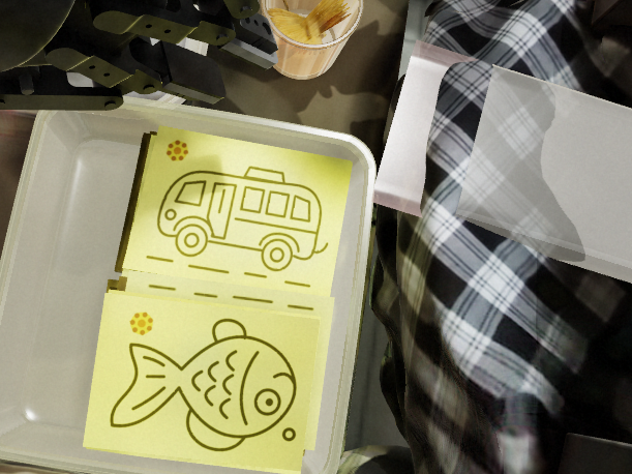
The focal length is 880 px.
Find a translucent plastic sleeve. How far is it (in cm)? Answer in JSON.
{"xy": [522, 179], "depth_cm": 44.1}
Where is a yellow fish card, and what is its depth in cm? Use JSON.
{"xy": [200, 368], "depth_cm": 48.0}
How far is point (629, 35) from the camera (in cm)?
46.8
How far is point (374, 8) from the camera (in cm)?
59.2
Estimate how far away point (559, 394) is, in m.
0.41
